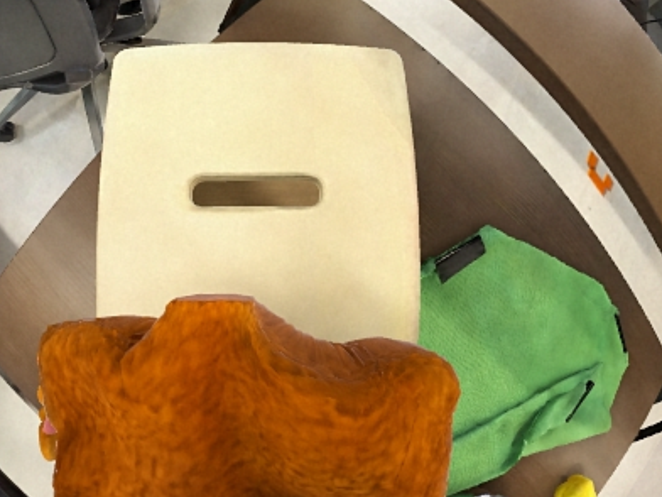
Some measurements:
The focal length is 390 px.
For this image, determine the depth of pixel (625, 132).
7.6 in.
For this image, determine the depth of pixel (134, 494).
2.4 in.
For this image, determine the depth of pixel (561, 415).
11.7 in.
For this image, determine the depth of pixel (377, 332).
6.9 in.
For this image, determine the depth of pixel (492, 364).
12.0 in.
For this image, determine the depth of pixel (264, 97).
6.7 in.
